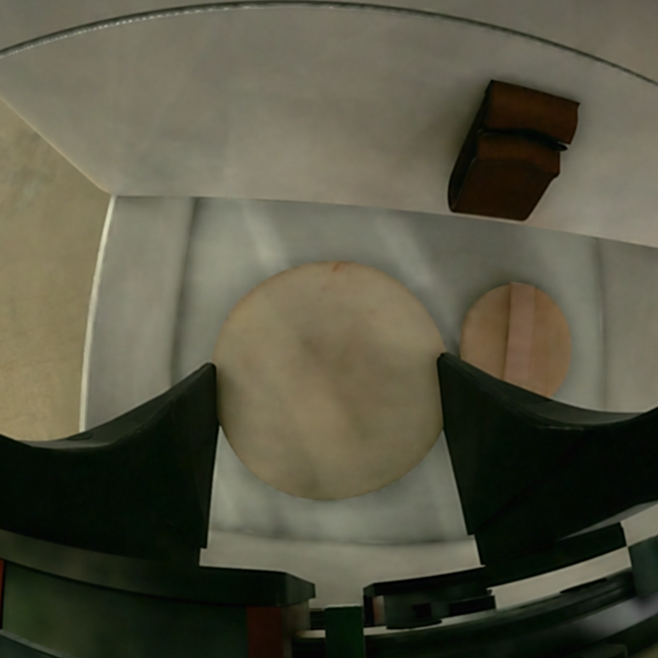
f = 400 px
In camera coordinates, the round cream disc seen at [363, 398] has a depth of 14cm.
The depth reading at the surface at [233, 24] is 5cm.
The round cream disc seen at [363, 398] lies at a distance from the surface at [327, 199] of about 7cm.
